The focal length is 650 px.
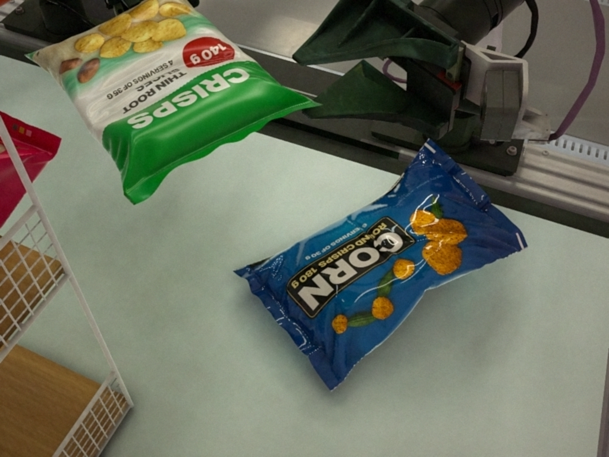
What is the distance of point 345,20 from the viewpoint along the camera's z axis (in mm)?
504

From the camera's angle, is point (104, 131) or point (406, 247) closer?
point (104, 131)

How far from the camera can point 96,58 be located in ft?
1.95

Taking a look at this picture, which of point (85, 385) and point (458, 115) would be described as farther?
point (458, 115)

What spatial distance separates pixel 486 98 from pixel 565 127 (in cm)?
8.0

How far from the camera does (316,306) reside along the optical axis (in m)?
0.67

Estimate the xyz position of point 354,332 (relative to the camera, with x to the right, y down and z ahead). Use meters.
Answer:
(0.051, 0.104, 0.651)

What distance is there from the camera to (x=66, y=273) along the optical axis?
1.505 ft

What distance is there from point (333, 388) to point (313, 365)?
0.100ft

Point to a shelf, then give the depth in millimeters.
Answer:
[30, 385], 647 millimeters

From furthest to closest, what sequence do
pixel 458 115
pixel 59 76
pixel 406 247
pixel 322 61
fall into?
1. pixel 458 115
2. pixel 406 247
3. pixel 59 76
4. pixel 322 61

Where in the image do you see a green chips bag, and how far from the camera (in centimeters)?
[156,91], 56.2 centimeters

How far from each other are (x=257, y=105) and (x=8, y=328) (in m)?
0.26

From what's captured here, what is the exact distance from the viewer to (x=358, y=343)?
2.130 feet

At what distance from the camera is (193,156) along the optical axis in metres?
0.52

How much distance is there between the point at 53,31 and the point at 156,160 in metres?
0.59

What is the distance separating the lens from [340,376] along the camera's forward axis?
0.65 metres

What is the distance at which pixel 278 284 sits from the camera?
70.3 centimetres

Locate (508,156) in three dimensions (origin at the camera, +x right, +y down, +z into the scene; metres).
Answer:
(0.272, -0.096, 0.864)
